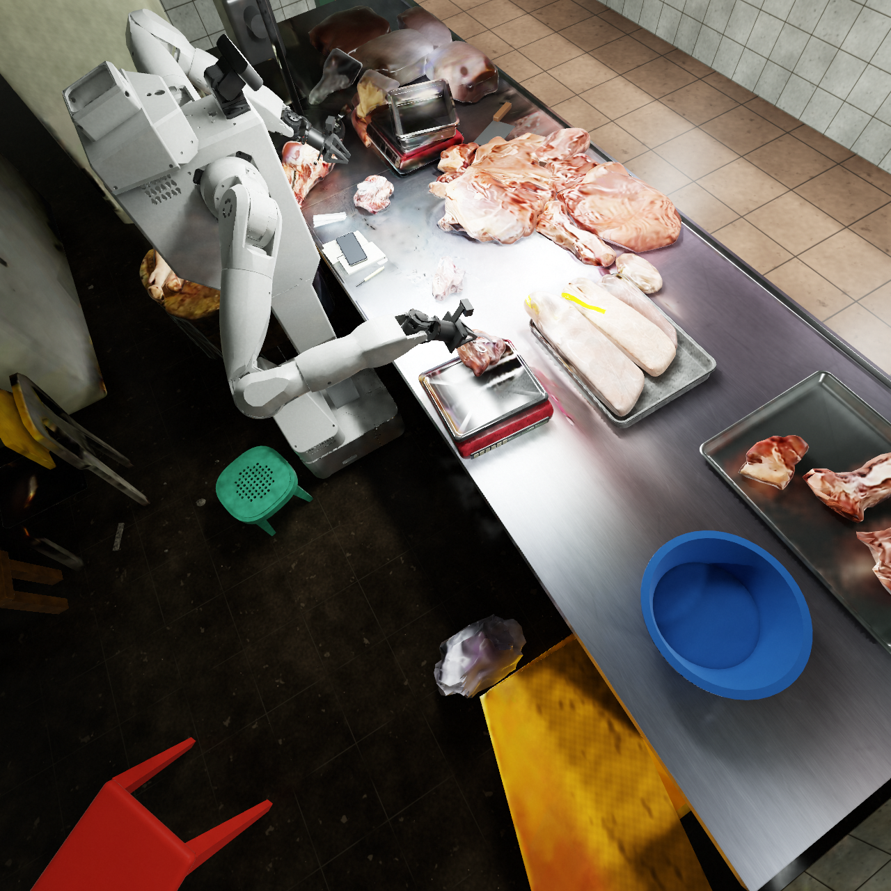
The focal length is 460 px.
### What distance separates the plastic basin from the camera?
1.16 m

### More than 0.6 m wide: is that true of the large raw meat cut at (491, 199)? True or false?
False

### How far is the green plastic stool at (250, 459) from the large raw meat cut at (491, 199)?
1.47 m

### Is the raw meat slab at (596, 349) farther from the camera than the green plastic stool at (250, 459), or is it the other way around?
The green plastic stool

